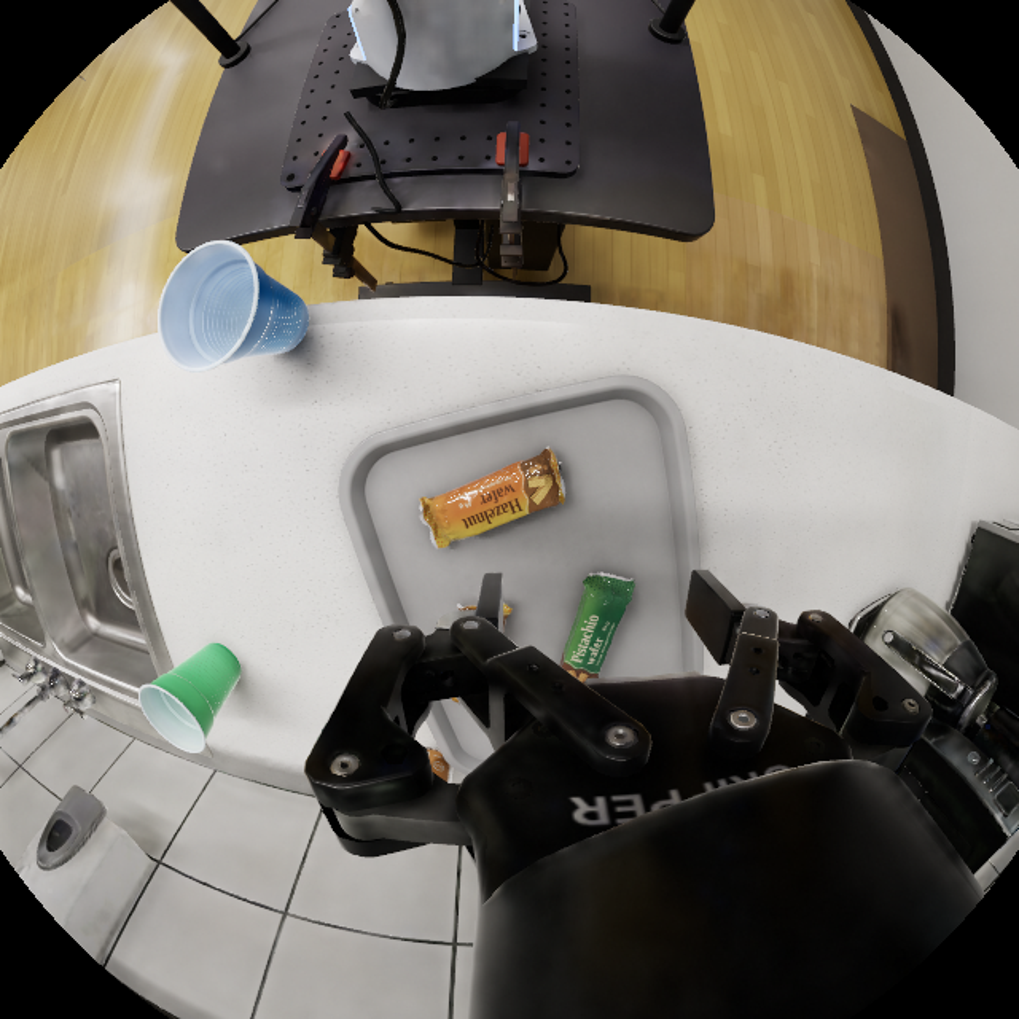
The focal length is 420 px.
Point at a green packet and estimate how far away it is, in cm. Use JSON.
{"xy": [597, 601], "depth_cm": 36.3}
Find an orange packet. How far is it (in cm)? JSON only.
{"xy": [446, 523], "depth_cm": 33.9}
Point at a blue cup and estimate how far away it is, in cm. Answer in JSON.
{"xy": [222, 295], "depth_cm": 25.4}
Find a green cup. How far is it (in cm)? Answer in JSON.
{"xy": [183, 723], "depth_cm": 33.4}
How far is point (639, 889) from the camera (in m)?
0.03
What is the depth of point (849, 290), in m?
1.05
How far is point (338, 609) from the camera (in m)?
0.39
